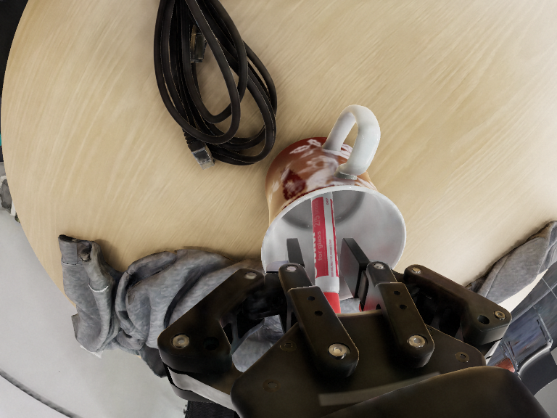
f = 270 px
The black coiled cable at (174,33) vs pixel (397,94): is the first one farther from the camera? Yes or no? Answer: No.
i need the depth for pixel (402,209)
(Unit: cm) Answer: 25.4 cm.
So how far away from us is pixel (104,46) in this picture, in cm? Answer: 16.4 cm.
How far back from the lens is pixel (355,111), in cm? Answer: 13.7 cm.
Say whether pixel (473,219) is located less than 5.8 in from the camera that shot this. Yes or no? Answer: No.
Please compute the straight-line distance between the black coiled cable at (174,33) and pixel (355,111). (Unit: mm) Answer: 139 mm.
